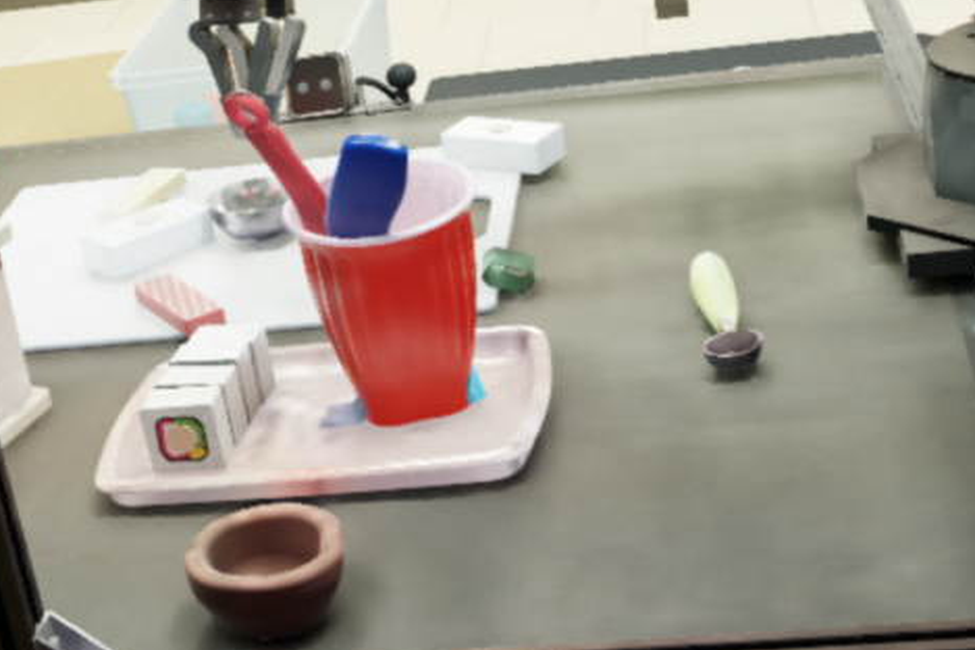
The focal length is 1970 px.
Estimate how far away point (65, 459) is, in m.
1.012
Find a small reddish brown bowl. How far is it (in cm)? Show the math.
Position in the image: (290, 588)
Endpoints: (185, 572), (342, 572)
Span in the image = 342 - 185 = 157 px
Actual span ≈ 6.7 cm
Depth = focal length · actual span / span in the image = 1970 · 6.7 / 157 = 84.1 cm
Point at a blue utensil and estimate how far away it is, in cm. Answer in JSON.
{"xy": [356, 198], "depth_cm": 89.9}
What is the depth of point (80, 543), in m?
0.930
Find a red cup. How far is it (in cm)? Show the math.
Position in the image: (425, 327)
Endpoints: (316, 308), (475, 279)
Span in the image = √((475 - 316)² + (308 - 279)²) = 162 px
Actual span ≈ 7.9 cm
Depth = focal length · actual span / span in the image = 1970 · 7.9 / 162 = 96.1 cm
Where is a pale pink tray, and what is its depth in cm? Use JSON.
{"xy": [420, 453], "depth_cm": 95.4}
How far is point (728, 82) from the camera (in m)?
1.410
